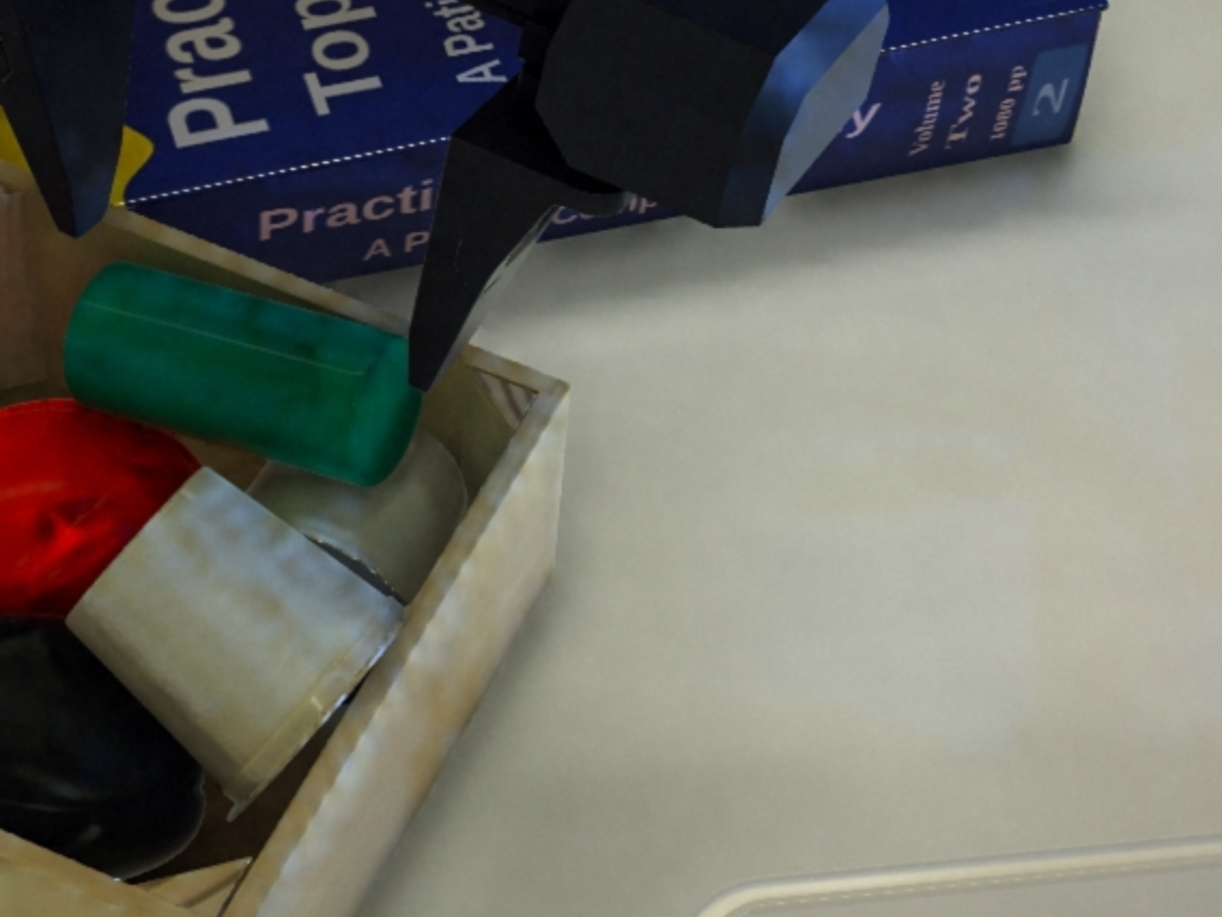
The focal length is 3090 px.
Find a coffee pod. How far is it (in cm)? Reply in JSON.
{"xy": [246, 601], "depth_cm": 52.8}
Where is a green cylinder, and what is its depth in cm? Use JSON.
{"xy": [246, 397], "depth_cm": 56.4}
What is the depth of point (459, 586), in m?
0.550
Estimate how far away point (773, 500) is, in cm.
64.3
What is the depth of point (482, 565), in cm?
56.1
